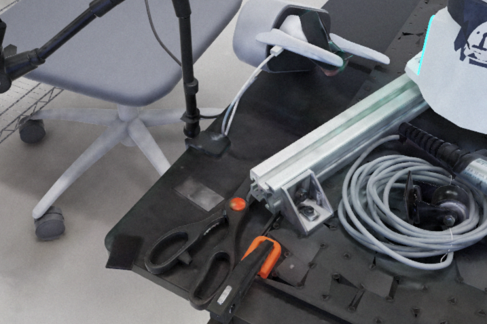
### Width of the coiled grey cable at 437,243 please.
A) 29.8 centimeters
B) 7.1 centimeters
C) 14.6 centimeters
C

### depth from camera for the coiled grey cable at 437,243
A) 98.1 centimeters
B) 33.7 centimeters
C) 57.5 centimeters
C

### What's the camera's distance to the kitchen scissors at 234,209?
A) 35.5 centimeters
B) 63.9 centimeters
B

